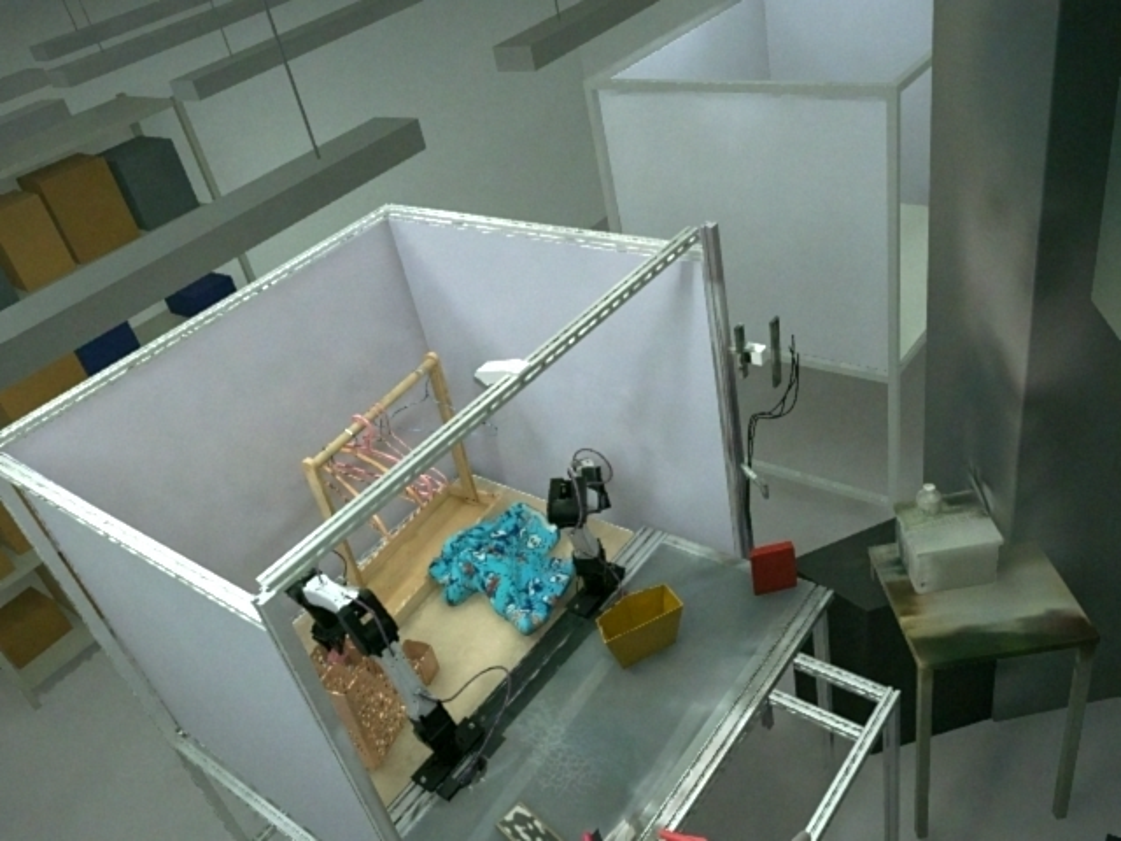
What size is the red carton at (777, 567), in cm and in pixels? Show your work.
Actual size ≈ 11.6 cm
Edge pixels: (751, 571), (795, 565)
Size in pixels = √((795 − 751)² + (571 − 565)²) = 44 px
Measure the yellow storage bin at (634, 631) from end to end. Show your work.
Actual size ≈ 22.1 cm
Edge pixels: (604, 642), (682, 603)
Size in pixels = √((682 − 604)² + (642 − 603)²) = 87 px
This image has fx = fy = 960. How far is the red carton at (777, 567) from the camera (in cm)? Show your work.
Distance from the camera = focal length × actual size / size in pixels = 960 × 11.6 / 44 = 253.1 cm
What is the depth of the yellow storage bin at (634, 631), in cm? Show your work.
Distance from the camera = focal length × actual size / size in pixels = 960 × 22.1 / 87 = 243.9 cm
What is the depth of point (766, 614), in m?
2.48
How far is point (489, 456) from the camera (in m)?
3.18
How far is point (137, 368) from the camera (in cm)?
230.1
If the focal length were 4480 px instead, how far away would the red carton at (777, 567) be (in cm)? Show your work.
Distance from the camera = focal length × actual size / size in pixels = 4480 × 11.6 / 44 = 1181.1 cm
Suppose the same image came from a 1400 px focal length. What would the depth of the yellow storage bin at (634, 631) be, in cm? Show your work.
Distance from the camera = focal length × actual size / size in pixels = 1400 × 22.1 / 87 = 355.6 cm
